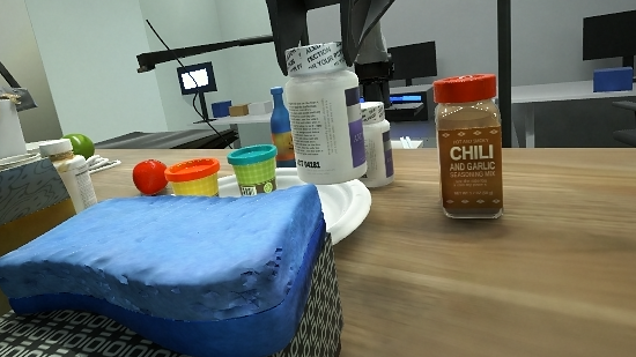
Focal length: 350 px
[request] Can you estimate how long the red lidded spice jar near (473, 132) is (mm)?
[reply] 89
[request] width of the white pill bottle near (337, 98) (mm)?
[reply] 44
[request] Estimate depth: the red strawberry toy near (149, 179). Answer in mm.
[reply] 438
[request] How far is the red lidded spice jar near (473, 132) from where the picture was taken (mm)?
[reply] 257
